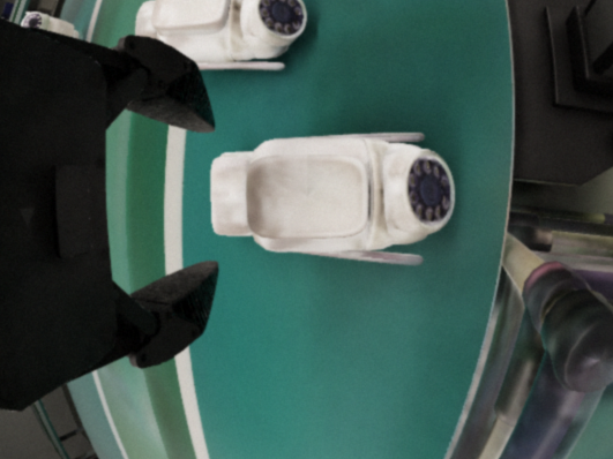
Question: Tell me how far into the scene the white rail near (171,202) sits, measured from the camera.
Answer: 40.6 cm

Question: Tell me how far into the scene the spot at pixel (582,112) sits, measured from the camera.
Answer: 46.1 cm

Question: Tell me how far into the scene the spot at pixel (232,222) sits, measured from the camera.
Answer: 20.9 cm

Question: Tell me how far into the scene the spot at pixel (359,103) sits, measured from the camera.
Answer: 27.2 cm

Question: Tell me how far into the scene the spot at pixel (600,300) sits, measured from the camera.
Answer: 8.4 cm

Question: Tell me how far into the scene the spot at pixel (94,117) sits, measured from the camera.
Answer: 6.6 cm

